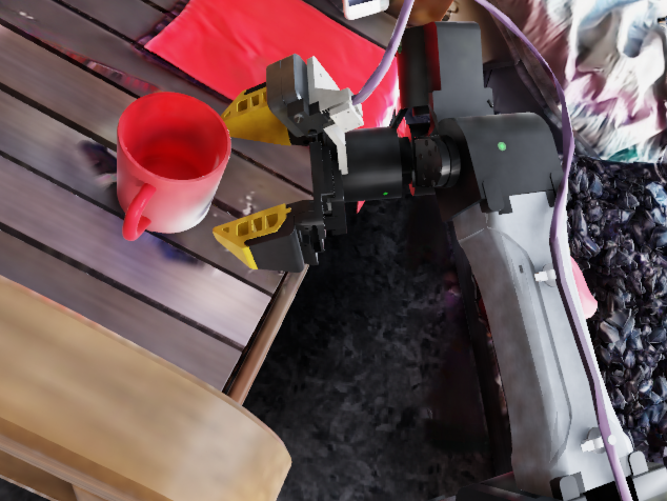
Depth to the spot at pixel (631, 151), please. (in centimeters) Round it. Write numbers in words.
One hundred three centimetres.
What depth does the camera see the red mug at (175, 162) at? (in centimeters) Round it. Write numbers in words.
Fifty-five centimetres.
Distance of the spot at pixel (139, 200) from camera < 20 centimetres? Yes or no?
No.
